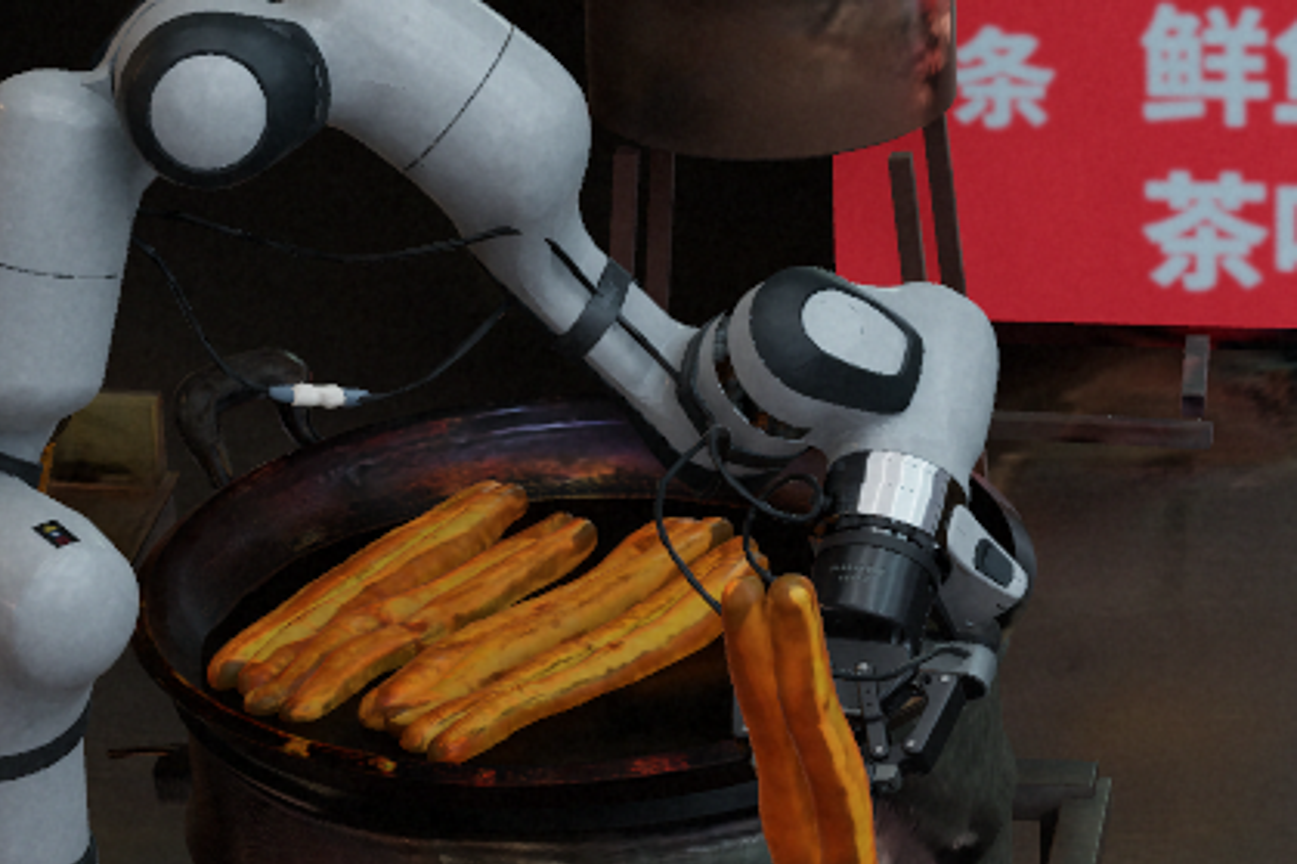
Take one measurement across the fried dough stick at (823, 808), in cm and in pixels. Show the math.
Physical size ≈ 6.8 cm
Edge pixels: (761, 822), (869, 799)
Apparent size = √((869 - 761)² + (822 - 799)²) = 110 px
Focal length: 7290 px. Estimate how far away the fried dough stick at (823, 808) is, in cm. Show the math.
Depth = focal length × physical size / apparent size = 7290 × 6.8 / 110 = 450.7 cm
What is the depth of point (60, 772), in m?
4.440
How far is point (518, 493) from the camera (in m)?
5.267
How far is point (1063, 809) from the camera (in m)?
5.353
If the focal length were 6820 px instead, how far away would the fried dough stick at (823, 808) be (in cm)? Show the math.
Depth = focal length × physical size / apparent size = 6820 × 6.8 / 110 = 421.6 cm
